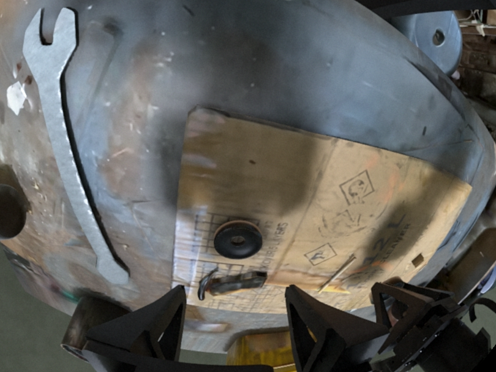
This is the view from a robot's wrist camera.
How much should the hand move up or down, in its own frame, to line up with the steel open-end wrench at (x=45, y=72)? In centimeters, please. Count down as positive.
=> -15.4
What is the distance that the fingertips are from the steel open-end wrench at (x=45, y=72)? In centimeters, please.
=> 21.1
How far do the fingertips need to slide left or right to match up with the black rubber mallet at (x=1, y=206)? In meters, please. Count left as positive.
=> +0.234
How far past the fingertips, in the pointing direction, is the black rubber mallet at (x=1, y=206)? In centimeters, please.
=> 1.0
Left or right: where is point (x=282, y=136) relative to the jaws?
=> right
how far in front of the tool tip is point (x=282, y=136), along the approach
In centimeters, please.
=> 3.9
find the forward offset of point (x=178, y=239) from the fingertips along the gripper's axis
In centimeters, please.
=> 6.0
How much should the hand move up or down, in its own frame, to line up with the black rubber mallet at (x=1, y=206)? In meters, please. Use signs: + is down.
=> -0.040
